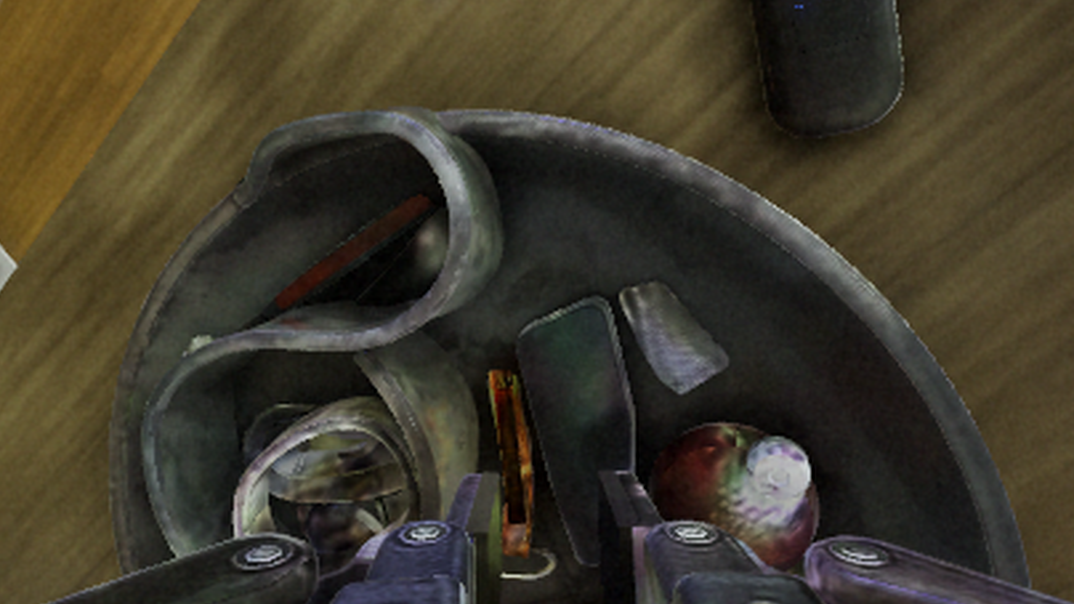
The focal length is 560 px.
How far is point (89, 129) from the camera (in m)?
1.135
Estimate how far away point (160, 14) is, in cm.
105.8
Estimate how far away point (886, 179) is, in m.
0.165
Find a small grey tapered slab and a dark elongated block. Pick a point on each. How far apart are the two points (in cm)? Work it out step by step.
Small grey tapered slab: at (665, 331), depth ~ 17.0 cm
Dark elongated block: at (559, 384), depth ~ 17.0 cm
Offset across the image ~ 3.6 cm
Depth offset = 17.0 - 17.0 = 0.0 cm
Straight-line distance = sqrt(offset across the image**2 + depth offset**2) = sqrt(3.6**2 + 0.0**2) = 3.6 cm
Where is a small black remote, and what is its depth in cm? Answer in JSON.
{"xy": [801, 3], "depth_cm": 15.1}
